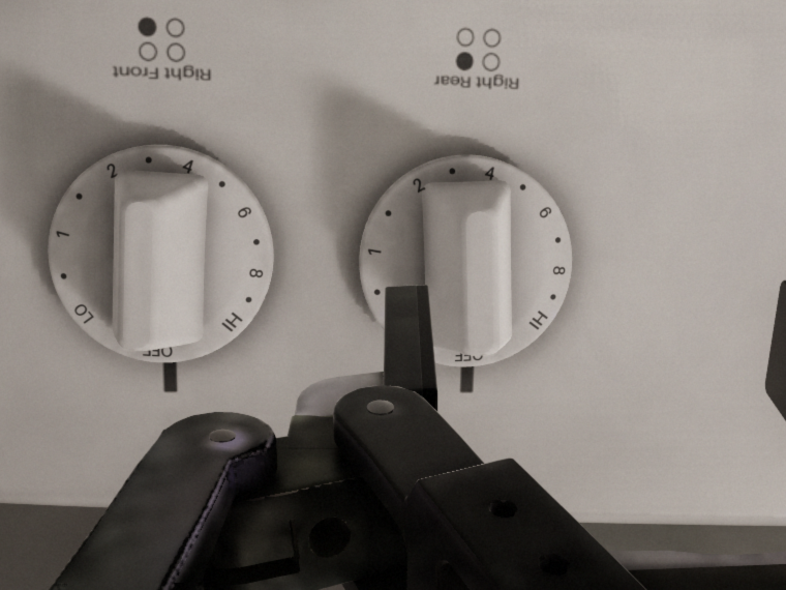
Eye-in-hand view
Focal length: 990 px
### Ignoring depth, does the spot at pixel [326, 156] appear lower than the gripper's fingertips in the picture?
No.

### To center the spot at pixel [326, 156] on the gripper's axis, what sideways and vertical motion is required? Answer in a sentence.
To face the spot at pixel [326, 156] head-on, the hand should translate 51 mm to the left and 8 mm up.

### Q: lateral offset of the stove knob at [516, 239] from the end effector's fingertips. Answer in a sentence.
Taken left-right from the claw, the stove knob at [516, 239] is located 5 mm to the left.

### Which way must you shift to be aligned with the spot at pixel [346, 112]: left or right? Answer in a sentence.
From the hand's current position, the spot at pixel [346, 112] is to the left.

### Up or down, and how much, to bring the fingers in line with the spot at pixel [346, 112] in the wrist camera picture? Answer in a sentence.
The up/down offset of the spot at pixel [346, 112] from the tool axis, in the gripper frame, is 18 mm up.

